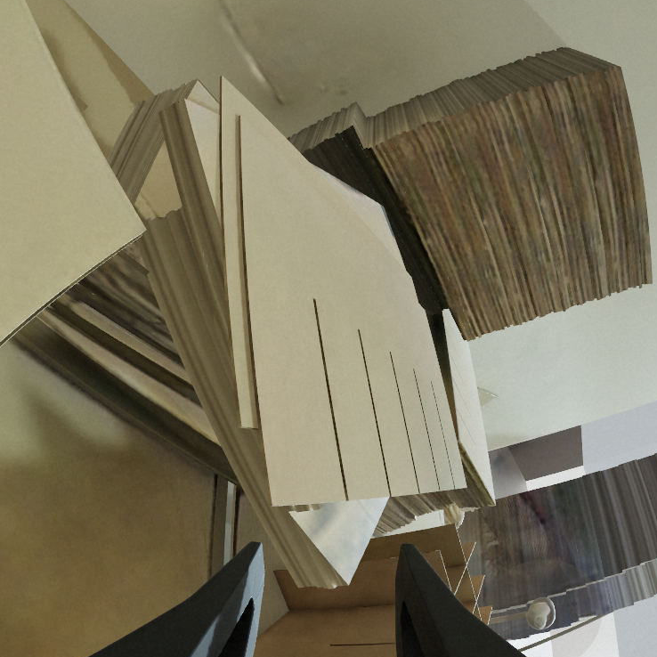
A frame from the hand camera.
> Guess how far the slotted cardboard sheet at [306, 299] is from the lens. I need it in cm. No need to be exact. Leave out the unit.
22
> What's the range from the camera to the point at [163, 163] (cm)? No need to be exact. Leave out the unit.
23
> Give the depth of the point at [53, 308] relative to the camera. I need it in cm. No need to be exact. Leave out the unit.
23
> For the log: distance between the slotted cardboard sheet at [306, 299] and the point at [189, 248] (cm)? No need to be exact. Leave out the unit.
6
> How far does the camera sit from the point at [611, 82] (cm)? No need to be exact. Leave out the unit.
38
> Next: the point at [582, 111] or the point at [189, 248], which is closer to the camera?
point at [189, 248]
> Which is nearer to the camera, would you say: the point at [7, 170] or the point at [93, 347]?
point at [7, 170]
